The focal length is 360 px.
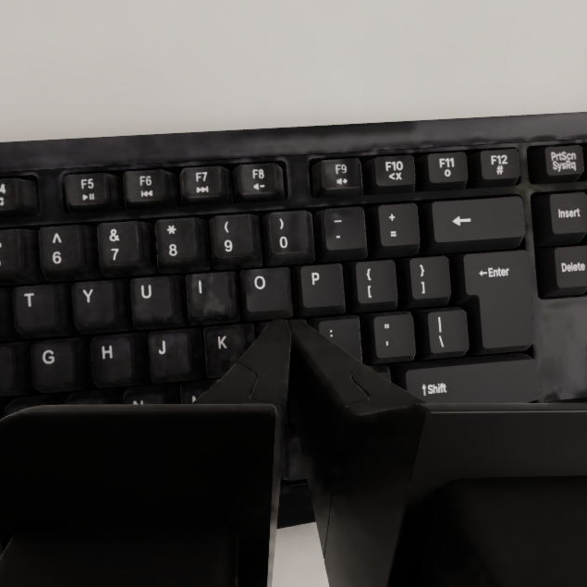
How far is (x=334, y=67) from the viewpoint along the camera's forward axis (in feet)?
0.501

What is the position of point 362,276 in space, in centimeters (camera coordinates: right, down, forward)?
(2.4, -0.6, 12.6)

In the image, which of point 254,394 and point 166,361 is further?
point 166,361

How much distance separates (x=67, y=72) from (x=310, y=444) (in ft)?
0.558

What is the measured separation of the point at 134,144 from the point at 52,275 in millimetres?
52

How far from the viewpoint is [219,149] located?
0.124m

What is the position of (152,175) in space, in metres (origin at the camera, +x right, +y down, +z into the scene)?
(-0.048, -0.040, 0.120)

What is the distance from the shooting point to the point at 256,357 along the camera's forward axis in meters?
0.079

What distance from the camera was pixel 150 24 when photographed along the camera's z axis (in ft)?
0.483

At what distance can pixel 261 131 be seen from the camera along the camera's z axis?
0.124 meters

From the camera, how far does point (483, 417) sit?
0.125ft

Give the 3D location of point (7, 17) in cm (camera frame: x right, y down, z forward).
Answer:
(-11.9, -11.5, 14.3)

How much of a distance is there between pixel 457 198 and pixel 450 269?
0.026 metres

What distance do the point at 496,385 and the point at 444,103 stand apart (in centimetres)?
11.7

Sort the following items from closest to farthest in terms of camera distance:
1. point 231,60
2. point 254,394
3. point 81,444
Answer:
point 81,444
point 254,394
point 231,60

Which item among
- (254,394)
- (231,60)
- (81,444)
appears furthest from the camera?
(231,60)

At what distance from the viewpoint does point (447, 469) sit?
40 millimetres

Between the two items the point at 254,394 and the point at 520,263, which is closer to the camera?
the point at 254,394

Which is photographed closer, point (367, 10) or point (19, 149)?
point (19, 149)

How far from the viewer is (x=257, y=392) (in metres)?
0.063

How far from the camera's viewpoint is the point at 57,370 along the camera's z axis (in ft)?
0.389

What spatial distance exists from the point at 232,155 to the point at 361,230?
52 mm
